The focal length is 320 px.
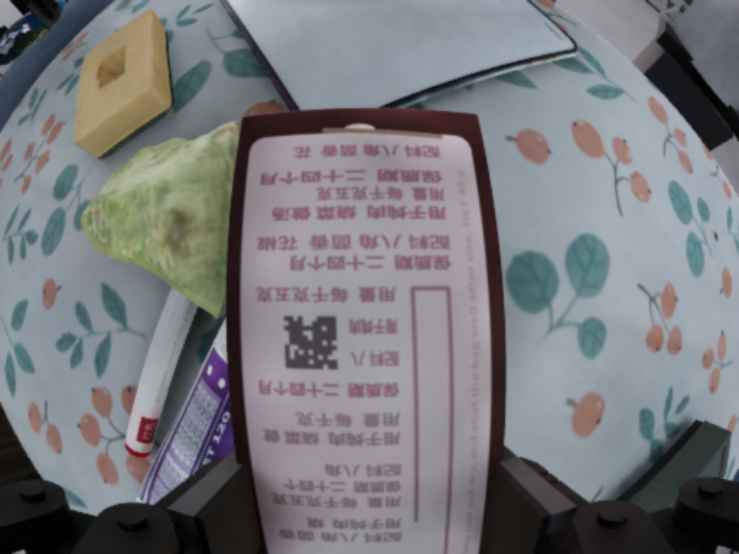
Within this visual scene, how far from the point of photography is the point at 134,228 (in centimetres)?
10.6

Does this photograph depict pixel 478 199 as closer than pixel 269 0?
Yes

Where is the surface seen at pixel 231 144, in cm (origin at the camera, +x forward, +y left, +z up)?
(12.5, 6.2, 5.9)

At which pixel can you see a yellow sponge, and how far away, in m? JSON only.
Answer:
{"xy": [132, 71], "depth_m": 0.128}

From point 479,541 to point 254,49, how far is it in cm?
25.2

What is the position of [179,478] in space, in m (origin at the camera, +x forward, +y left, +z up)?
(0.107, 0.087, -0.092)

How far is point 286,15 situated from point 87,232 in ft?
0.615

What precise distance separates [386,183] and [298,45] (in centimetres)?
16.6

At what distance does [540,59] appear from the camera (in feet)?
0.528

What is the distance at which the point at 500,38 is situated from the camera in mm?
163

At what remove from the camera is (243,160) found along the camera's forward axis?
0.207ft

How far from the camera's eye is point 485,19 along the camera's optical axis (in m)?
0.166

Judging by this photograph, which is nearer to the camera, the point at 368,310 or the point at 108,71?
the point at 368,310

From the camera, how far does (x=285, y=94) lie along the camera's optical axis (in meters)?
0.152

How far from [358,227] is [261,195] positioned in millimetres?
21

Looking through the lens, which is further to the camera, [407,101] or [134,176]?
[407,101]

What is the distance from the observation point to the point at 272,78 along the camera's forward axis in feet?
0.506

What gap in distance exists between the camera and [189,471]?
106mm
